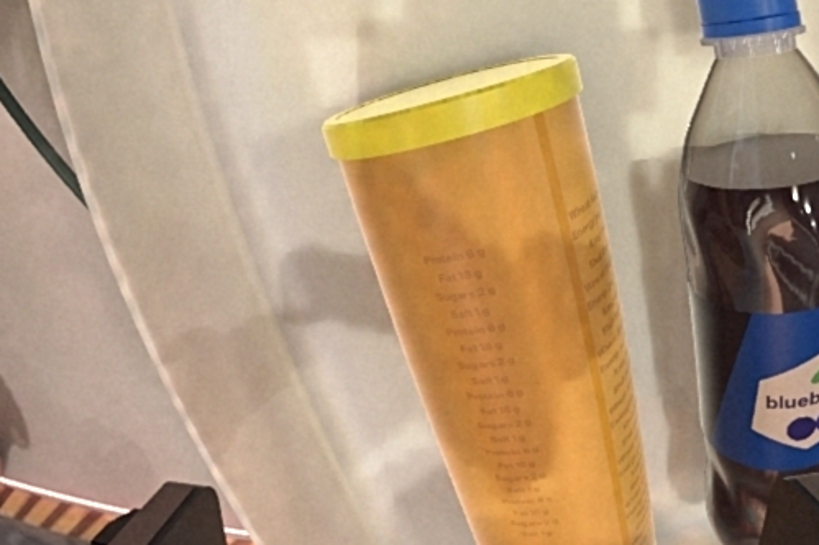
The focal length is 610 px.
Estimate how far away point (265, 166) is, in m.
0.205
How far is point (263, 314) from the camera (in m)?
0.211
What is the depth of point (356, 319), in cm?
22.3
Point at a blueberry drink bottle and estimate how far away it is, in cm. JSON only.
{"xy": [785, 357], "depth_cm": 16.3}
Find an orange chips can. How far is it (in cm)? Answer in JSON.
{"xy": [484, 306], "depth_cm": 14.7}
